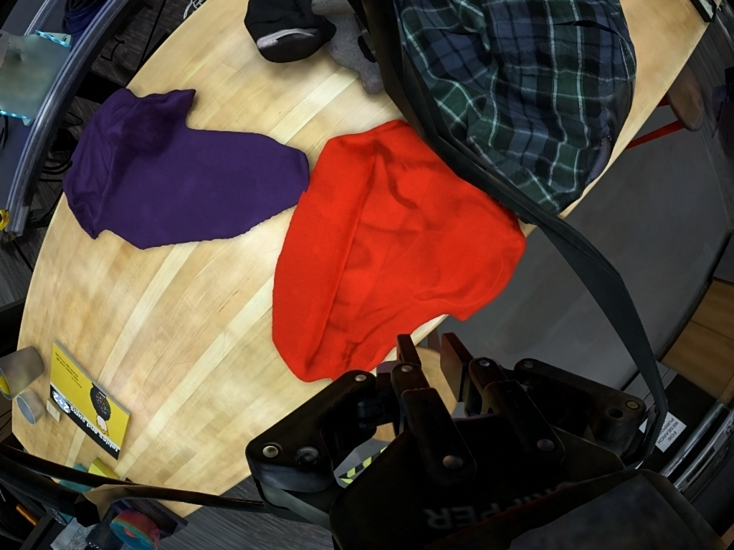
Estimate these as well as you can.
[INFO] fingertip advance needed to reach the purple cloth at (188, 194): 0.22 meters.
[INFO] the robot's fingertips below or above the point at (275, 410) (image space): Above.
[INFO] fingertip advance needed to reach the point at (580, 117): 0.12 meters.
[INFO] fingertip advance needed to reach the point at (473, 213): 0.20 meters.
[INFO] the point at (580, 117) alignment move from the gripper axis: Right by 0.20 meters, then up by 0.19 meters.
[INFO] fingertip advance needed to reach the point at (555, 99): 0.13 meters.
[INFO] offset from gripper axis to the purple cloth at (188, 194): Left by 0.26 meters, then up by 0.10 meters.
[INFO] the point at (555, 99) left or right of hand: Right.
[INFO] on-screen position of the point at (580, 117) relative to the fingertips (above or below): Above.
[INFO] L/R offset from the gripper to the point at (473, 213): Right by 0.10 meters.
